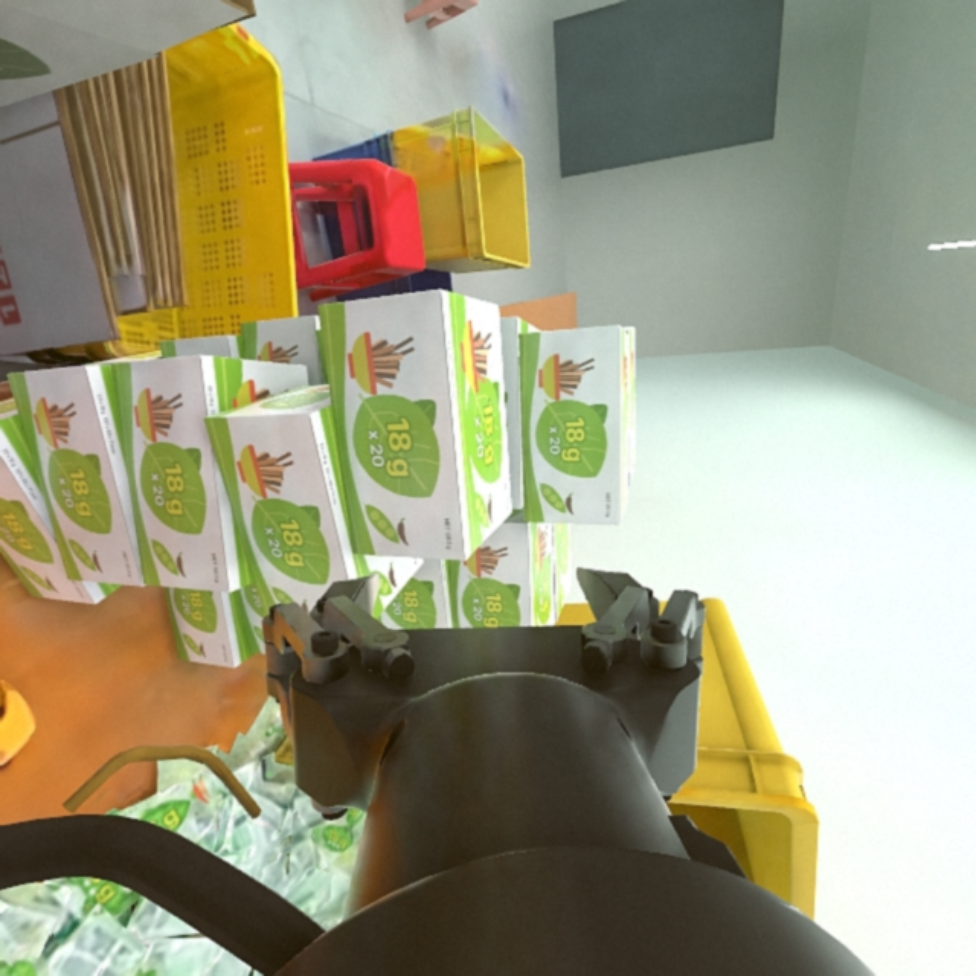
Q: How big is the gap between the gripper tips and the white green product box @ (392, 423)?
1. 5 cm
2. 9 cm
3. 3 cm
A: 2
Q: How far does the spot at pixel (420, 311) sit to either side of the jaws?
1. 3 cm to the right
2. 3 cm to the left
A: 2
Q: fingertips—the spot at pixel (465, 467) distance?
1. 7 cm
2. 29 cm
3. 14 cm
A: 1
Q: Vertically, in the tool's frame, how far is it from the tool tip's line to the spot at pixel (487, 365)?
1. 10 cm up
2. 10 cm down
A: 1
